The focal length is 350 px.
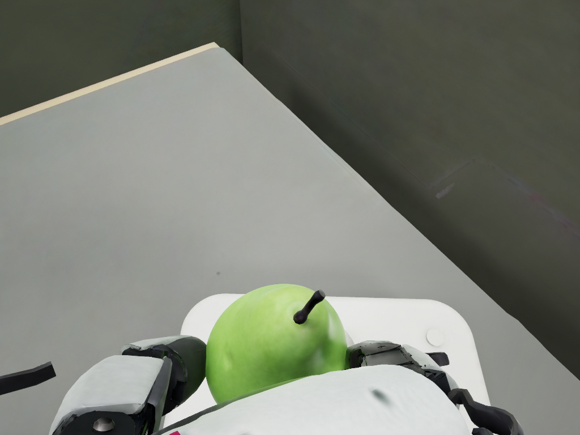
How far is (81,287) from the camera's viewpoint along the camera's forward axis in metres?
0.422

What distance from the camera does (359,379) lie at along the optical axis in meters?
0.080

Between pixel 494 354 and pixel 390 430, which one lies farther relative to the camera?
pixel 494 354

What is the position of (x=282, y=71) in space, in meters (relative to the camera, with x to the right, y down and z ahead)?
(-0.019, -0.391, 0.941)

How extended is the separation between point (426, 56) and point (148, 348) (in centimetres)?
56.4

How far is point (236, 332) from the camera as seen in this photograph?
0.155 meters

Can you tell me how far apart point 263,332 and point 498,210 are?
1.771ft

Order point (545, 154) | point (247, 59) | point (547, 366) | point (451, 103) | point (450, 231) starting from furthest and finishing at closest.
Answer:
point (247, 59)
point (450, 231)
point (451, 103)
point (545, 154)
point (547, 366)

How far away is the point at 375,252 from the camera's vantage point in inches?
17.99

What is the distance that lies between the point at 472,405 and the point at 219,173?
0.480 meters

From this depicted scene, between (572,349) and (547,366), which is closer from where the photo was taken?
(547,366)

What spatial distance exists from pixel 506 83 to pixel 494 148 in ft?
0.308

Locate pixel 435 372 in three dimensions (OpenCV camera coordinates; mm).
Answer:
(40, 42, 96)

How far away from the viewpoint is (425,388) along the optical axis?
79 millimetres

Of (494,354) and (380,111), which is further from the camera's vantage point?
(380,111)

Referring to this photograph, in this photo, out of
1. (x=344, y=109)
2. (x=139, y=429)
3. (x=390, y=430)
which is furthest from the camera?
(x=344, y=109)

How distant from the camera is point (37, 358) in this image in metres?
0.377

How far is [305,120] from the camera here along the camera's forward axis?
96.2 cm

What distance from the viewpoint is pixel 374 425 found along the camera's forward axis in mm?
67

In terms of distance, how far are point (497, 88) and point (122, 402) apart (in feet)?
1.772

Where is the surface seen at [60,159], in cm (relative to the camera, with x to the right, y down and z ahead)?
(-34.8, -8.8, 53.4)

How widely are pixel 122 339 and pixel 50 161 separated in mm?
315

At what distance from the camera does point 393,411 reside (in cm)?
7.1
